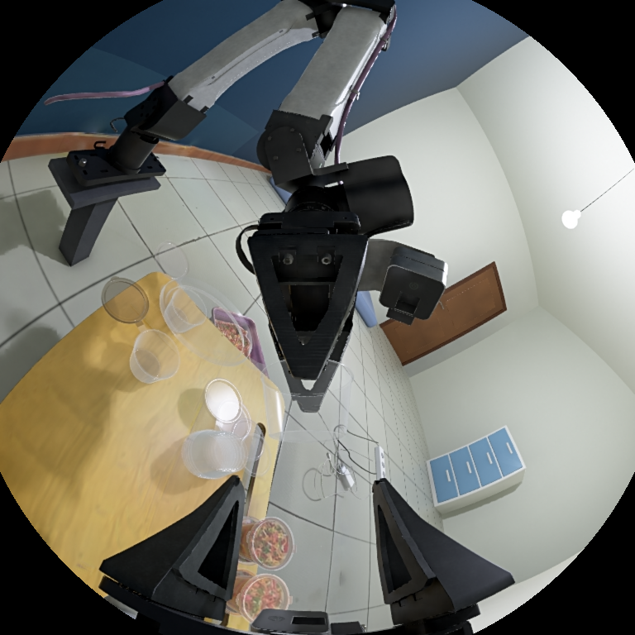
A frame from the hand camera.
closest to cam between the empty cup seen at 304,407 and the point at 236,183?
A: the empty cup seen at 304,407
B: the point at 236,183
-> A
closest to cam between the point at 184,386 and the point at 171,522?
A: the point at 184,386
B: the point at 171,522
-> B
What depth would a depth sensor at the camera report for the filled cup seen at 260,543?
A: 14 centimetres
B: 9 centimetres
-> A
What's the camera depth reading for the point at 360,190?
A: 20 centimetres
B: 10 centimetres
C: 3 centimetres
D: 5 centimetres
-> A
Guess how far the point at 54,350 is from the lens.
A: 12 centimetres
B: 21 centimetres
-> A
